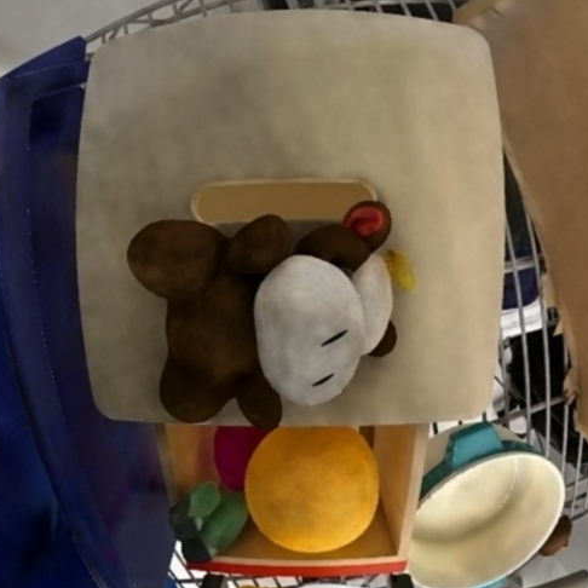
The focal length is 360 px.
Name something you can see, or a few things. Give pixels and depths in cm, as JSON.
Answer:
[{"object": "yellow ball", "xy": [340, 477], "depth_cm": 12.9}, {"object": "brown toy", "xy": [236, 289], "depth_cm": 8.7}]

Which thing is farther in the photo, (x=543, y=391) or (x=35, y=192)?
(x=543, y=391)

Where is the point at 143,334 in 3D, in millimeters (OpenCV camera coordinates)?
(-52, 13, 117)

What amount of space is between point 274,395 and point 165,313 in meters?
0.052

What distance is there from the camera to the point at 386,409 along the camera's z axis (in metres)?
0.116

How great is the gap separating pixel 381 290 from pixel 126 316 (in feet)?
0.279

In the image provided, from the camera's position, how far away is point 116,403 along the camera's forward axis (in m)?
0.120

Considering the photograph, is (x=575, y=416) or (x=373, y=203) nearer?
(x=373, y=203)

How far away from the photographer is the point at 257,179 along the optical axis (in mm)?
112

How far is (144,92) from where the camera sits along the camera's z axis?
10.9 centimetres

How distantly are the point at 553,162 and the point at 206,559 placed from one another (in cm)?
29.6

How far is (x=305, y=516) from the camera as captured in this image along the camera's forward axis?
0.121 m

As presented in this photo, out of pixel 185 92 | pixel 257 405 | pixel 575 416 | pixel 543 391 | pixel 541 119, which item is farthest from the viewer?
pixel 543 391

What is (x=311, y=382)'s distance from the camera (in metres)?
0.077

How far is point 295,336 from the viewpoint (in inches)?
2.86

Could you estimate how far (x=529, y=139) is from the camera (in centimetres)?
18.4

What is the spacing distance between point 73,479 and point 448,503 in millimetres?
260

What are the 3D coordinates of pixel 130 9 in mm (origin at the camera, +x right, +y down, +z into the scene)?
(-406, -722, 645)
